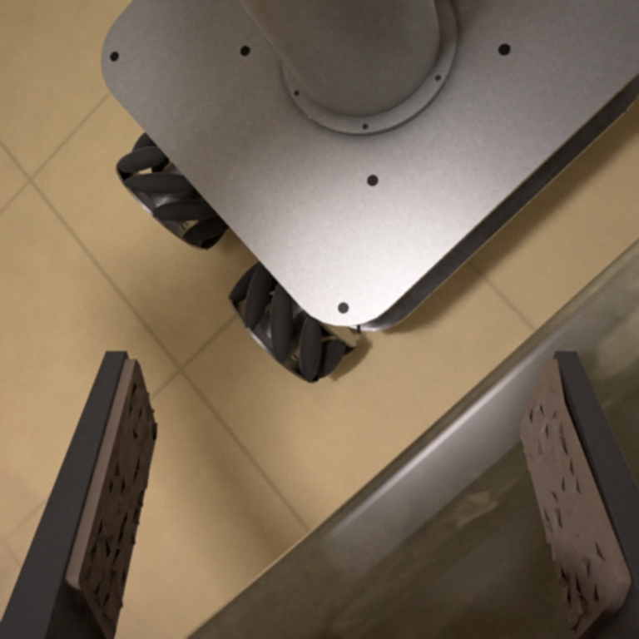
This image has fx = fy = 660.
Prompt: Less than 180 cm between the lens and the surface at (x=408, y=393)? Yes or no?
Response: yes

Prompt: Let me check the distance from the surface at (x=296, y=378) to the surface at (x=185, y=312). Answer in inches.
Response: 8.6 in

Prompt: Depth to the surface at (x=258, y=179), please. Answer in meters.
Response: 0.749 m

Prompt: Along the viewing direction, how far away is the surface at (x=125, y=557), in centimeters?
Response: 12.2 cm

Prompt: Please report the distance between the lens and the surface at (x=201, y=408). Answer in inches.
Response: 42.1 in

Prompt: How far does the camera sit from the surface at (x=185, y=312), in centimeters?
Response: 108.7 cm

